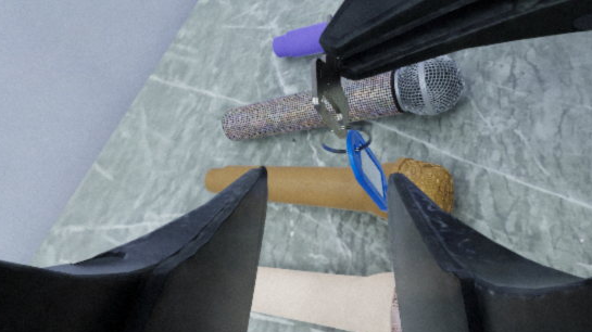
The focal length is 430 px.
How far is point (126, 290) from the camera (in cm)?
6.1
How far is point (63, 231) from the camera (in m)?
0.51
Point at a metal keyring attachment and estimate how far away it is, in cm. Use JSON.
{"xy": [331, 89], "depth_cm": 14.4}
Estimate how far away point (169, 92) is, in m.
0.58
